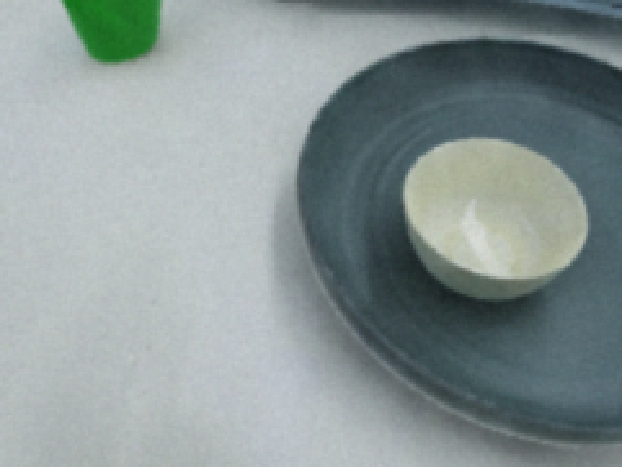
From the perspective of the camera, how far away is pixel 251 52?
1.323 ft

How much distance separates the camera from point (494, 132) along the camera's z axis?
340 millimetres

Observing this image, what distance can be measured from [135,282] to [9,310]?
0.210 ft

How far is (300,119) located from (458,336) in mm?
164

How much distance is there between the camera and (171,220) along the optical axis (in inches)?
12.03

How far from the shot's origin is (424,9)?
0.447 meters

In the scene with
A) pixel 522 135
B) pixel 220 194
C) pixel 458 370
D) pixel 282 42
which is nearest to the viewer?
pixel 458 370

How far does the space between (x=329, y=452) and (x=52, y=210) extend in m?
0.192

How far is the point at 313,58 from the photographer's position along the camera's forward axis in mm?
399

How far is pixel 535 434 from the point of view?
198 mm

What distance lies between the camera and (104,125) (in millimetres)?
355

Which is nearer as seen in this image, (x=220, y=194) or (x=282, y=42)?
(x=220, y=194)

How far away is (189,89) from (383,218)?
15.9 cm

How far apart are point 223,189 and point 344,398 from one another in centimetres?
13.1

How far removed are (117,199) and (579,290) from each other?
23.5cm

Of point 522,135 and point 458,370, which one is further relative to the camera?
point 522,135

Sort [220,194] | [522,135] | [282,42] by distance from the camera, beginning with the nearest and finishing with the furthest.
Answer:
[220,194], [522,135], [282,42]

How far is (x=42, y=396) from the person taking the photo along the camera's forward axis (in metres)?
0.241

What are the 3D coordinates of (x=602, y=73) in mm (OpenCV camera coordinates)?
(178, -100, 344)

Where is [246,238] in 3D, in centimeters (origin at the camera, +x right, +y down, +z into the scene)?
(-3.1, 0.2, 29.8)

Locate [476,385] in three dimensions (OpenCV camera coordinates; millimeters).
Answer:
(66, 61, 238)

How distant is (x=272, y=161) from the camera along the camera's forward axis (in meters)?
0.334
